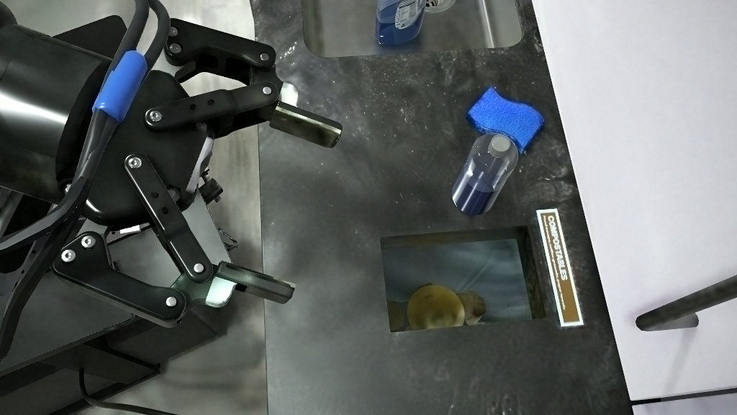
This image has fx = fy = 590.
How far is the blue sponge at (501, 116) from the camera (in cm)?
96.0
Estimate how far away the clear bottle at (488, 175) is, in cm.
81.8
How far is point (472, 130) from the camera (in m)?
0.97
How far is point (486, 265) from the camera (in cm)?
128.1
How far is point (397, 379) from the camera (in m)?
0.82
